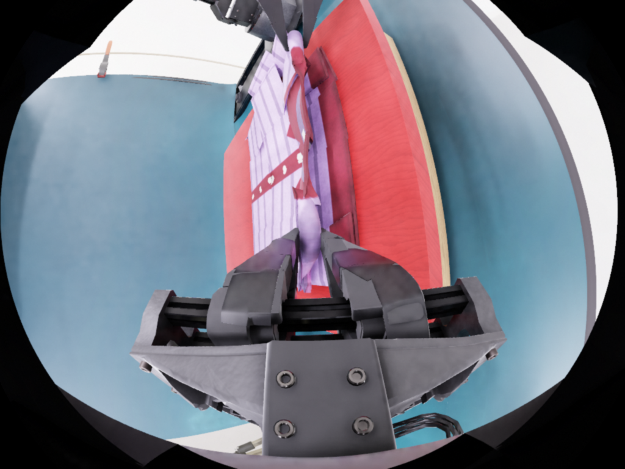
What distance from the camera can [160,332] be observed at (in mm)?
79

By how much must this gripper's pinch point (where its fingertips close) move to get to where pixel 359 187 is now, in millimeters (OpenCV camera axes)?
(41, -35, 25)

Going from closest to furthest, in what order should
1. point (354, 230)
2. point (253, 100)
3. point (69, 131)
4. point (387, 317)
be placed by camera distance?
point (387, 317), point (354, 230), point (253, 100), point (69, 131)

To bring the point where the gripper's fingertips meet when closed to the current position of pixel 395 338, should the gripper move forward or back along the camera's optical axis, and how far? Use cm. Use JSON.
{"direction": "back", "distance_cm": 9.5}

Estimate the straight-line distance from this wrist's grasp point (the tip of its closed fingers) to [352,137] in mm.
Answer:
94

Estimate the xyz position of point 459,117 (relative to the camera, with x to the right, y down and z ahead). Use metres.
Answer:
(0.143, -0.113, 0.181)

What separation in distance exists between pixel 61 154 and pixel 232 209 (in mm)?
614

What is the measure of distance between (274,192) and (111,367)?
2.101ft

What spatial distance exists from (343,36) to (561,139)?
0.23 metres

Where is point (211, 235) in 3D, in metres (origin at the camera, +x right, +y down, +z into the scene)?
(-0.292, 0.003, 0.648)

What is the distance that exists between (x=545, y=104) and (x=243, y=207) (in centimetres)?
46.7

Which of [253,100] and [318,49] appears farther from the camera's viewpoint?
[253,100]

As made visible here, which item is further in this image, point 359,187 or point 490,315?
point 359,187

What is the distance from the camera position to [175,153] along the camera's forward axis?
62.3 cm

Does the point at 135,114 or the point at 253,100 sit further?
the point at 135,114

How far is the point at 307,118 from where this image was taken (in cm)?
18.7

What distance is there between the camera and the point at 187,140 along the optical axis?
2.129 feet

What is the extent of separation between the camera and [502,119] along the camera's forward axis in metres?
0.15

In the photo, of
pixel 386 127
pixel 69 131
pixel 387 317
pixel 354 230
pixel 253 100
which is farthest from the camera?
pixel 69 131

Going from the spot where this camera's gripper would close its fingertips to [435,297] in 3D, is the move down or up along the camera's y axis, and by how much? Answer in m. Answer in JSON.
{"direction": "down", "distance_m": 0.030}

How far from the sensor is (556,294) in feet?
0.37

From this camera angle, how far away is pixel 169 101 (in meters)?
0.63

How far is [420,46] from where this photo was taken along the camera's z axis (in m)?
0.20

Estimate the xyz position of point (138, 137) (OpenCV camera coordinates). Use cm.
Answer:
(-53.6, -29.9, 55.7)

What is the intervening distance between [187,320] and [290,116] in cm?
21.8

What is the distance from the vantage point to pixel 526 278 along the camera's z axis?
13.8 centimetres

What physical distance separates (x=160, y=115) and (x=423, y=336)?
0.87 meters
